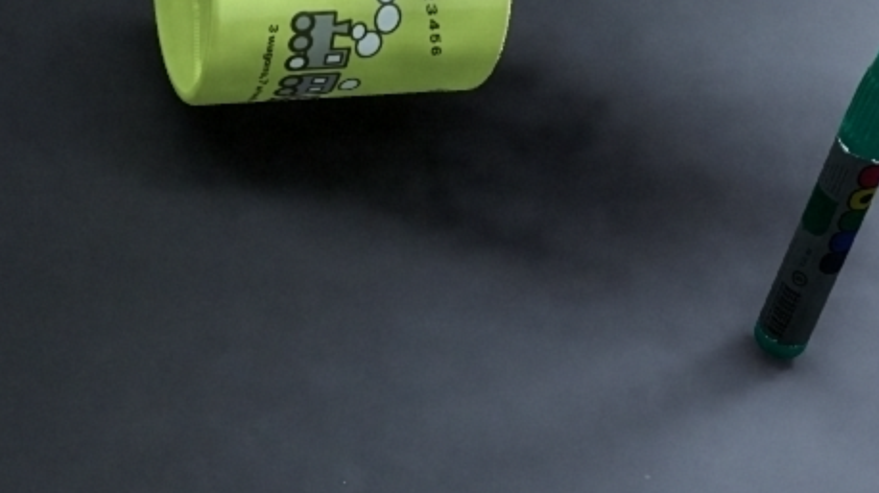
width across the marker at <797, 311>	0.7 inches.
